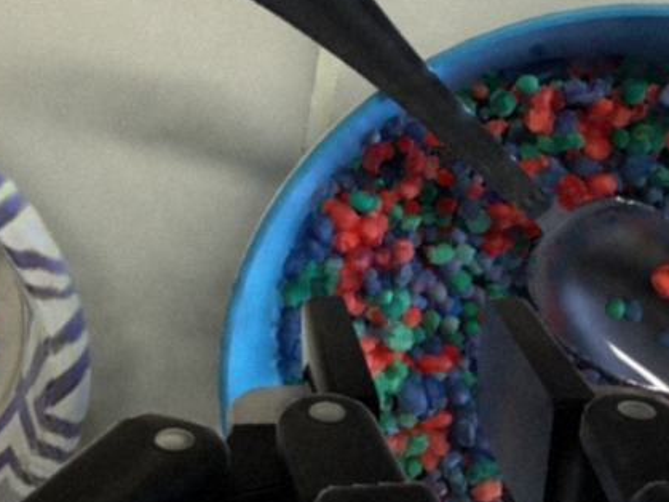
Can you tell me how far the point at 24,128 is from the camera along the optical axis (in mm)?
285

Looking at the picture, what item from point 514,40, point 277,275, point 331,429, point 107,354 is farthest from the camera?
point 107,354

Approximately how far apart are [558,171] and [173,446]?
0.557 ft

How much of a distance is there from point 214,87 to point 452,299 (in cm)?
8.6

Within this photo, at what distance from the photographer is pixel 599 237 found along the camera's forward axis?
0.894ft

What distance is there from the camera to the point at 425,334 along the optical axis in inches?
11.10

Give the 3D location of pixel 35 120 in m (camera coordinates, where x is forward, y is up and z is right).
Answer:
(0.285, 0.036, -0.083)

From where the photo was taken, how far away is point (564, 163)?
0.270 m

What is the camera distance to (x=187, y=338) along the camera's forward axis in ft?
1.015

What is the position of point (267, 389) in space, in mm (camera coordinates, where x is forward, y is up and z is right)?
(141, -19, -9)

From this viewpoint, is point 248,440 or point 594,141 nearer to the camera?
point 248,440

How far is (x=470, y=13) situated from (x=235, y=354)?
11.2cm

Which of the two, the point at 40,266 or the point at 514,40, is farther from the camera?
the point at 40,266

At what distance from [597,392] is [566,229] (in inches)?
5.01

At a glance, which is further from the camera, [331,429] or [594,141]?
[594,141]

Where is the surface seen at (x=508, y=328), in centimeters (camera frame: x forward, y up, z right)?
(15.6, -1.1, 2.5)

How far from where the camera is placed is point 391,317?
10.33 inches

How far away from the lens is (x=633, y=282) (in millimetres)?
280

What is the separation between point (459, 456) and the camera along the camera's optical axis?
28.2cm

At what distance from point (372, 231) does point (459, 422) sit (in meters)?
0.062

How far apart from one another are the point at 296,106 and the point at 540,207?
0.078 meters

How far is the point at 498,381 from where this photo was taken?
0.528 ft

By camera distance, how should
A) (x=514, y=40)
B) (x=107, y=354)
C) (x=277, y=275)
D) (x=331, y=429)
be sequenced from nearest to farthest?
(x=331, y=429), (x=514, y=40), (x=277, y=275), (x=107, y=354)
